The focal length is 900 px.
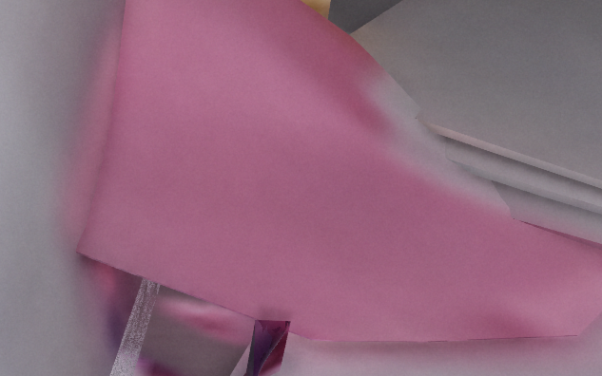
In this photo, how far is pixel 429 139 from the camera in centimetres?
47.8

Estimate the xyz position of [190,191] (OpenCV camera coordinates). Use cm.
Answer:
(-4.9, 0.1, 39.4)

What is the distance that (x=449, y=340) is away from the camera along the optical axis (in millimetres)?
378

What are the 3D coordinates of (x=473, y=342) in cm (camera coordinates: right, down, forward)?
(7.4, 6.6, 38.6)

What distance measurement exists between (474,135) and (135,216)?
0.623ft

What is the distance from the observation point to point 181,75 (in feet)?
1.406

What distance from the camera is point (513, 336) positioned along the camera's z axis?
382 mm

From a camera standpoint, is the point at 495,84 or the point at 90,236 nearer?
the point at 90,236

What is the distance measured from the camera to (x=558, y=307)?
0.398 meters

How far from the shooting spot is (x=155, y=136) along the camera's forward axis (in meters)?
0.405

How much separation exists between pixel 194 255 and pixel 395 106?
16.1 cm

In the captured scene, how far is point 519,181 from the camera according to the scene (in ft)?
1.493

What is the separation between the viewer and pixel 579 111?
48.9 centimetres

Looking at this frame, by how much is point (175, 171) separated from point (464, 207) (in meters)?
0.143

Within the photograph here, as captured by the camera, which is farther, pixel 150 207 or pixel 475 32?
pixel 475 32

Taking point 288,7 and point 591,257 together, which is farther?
point 288,7

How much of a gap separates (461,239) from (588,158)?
88 millimetres
